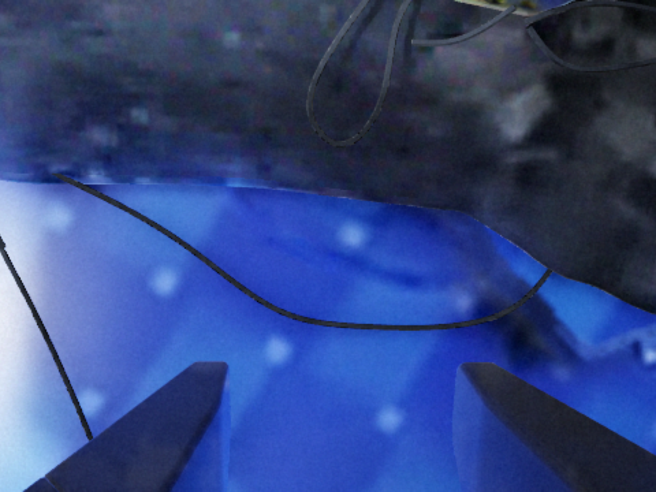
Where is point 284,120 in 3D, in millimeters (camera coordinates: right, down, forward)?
(-7, -20, 144)

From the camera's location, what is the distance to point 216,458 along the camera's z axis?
3.53 inches

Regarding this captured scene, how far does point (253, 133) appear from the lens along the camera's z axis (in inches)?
5.69

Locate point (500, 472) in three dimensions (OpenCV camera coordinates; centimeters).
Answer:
(1.7, 2.2, 8.8)

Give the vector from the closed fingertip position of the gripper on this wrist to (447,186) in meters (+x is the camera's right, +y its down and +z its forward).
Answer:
(0.018, -0.029, 0.039)

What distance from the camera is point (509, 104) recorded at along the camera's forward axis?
0.456ft

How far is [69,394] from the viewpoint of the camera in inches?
5.82

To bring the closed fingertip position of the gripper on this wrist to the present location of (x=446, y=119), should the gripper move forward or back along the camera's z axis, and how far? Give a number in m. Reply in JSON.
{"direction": "forward", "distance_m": 0.034}

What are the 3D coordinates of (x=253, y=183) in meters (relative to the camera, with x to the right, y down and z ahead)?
(-0.012, -0.010, 0.147)

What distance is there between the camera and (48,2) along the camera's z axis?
13.7 centimetres

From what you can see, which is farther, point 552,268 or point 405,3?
point 552,268

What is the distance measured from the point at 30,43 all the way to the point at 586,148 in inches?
3.49

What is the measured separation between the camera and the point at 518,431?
0.08 meters

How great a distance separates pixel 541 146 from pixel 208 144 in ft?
0.18

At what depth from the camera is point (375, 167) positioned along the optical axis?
5.76 inches

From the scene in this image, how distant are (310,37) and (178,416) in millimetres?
74

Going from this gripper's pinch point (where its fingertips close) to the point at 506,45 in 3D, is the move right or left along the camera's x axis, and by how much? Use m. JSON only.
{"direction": "right", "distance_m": 0.025}

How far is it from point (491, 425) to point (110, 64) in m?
0.09

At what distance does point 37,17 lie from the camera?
0.14 meters

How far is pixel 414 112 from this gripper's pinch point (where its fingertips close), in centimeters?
5.4

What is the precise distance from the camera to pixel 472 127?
0.14m
